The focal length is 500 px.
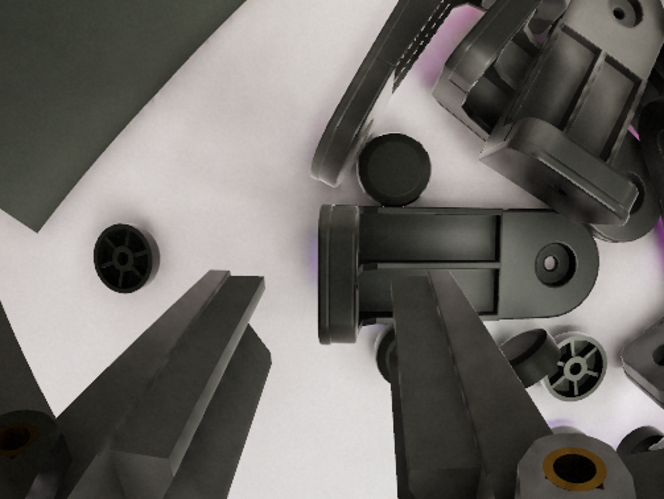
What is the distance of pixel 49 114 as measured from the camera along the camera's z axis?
0.124 meters

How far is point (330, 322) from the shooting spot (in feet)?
0.380

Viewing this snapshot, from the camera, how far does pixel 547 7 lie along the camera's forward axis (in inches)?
4.80

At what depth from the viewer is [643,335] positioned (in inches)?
5.74

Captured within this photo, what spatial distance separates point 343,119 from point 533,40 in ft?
0.228

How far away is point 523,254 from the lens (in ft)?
0.471

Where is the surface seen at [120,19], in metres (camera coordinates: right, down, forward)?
(-0.059, -0.061, 0.117)

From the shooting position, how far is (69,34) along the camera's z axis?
108 millimetres

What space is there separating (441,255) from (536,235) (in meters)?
0.030

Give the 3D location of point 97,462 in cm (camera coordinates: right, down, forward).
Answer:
(-2.6, 2.3, 4.7)

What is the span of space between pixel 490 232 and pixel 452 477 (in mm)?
112

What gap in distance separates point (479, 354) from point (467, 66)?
2.93 inches

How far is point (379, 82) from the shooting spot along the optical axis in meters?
0.117

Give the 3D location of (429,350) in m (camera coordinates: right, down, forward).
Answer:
(0.014, 0.015, 0.071)

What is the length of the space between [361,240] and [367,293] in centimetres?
1.7

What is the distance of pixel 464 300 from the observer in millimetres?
85

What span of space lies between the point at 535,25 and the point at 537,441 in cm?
13.7

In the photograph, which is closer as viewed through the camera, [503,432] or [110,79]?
[503,432]

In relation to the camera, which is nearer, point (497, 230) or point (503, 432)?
point (503, 432)

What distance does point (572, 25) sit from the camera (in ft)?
0.413
